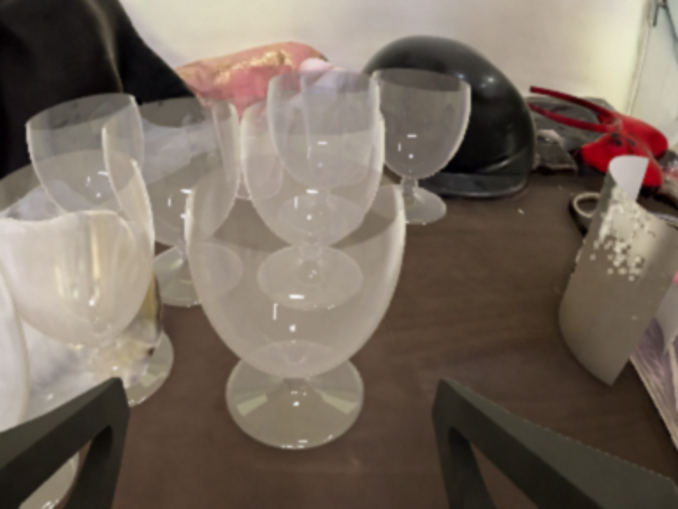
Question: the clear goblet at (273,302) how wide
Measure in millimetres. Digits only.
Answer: 61

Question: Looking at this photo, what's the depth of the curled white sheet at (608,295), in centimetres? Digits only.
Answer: 18.8

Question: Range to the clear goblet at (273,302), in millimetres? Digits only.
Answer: 126

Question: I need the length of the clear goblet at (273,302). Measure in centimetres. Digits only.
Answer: 12.7

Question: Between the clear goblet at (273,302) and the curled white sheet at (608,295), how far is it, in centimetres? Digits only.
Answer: 18.1

